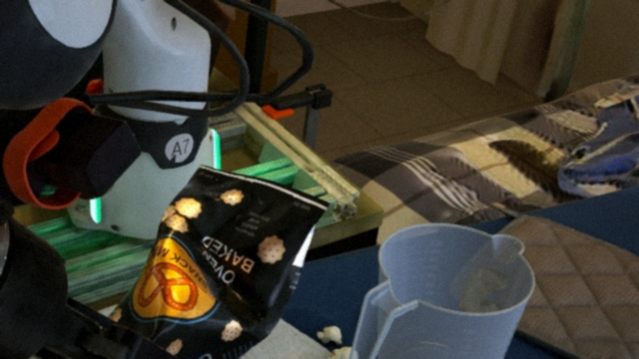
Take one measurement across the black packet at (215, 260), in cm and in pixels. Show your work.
Physical span ≈ 9.7 cm
Endpoints: (157, 229), (290, 300)
Apparent span = √((290 − 157)² + (300 − 229)²) = 151 px
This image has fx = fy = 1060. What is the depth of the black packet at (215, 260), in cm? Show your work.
Distance from the camera = focal length × physical span / apparent span = 1060 × 9.7 / 151 = 68.1 cm
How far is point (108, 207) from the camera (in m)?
1.153
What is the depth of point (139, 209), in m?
1.150
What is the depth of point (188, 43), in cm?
107.3
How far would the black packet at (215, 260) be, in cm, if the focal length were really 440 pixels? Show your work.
Distance from the camera = focal length × physical span / apparent span = 440 × 9.7 / 151 = 28.3 cm
